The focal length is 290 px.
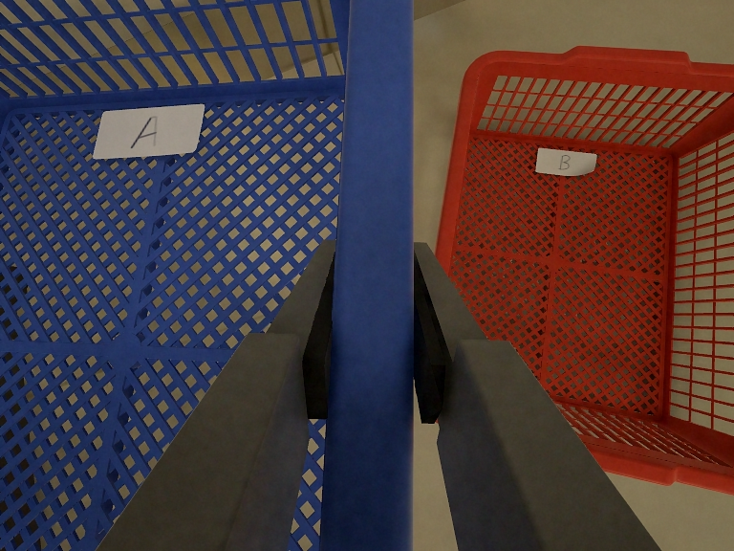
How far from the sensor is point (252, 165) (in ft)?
0.512

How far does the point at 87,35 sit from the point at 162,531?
218mm

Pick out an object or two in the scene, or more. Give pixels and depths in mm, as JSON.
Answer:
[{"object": "red basket", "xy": [466, 120], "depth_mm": 263}, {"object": "blue basket", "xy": [379, 159], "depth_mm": 50}]

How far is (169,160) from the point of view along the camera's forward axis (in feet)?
0.538

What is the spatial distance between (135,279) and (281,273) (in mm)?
78

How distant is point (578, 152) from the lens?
333 mm

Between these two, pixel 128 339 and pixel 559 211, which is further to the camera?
pixel 559 211

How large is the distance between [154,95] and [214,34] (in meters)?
0.060

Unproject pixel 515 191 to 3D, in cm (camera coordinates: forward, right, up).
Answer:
(33.8, 17.3, 9.7)

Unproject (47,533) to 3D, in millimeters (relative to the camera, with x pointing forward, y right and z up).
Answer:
(130, -144, -116)

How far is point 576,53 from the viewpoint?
25.5 centimetres

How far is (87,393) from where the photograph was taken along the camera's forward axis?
140 millimetres

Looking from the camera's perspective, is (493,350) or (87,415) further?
(87,415)

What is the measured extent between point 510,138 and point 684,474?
13.41 inches

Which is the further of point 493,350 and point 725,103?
point 725,103

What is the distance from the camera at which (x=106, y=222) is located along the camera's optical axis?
159 mm

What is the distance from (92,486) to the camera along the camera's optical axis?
13.1cm

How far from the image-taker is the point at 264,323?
0.138 m
